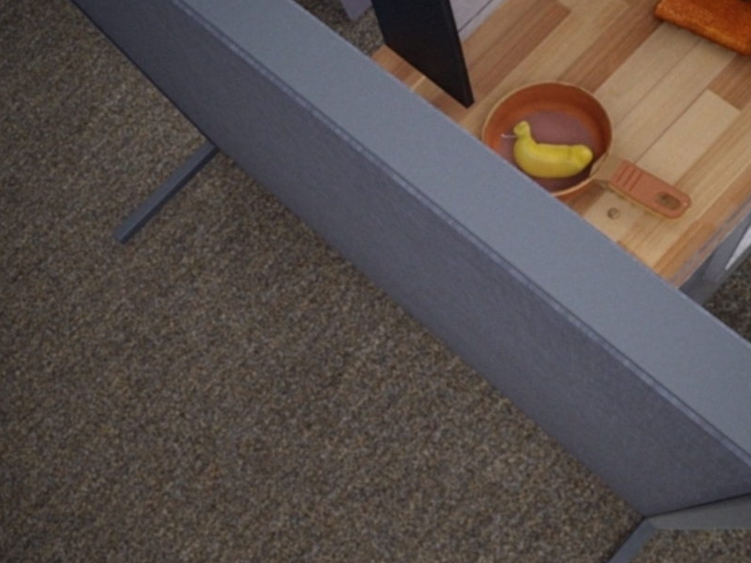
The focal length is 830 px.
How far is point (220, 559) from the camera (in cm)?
107.4
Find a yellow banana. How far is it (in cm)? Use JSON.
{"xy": [535, 153], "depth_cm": 57.5}
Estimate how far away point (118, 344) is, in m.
1.188
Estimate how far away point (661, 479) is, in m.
0.529
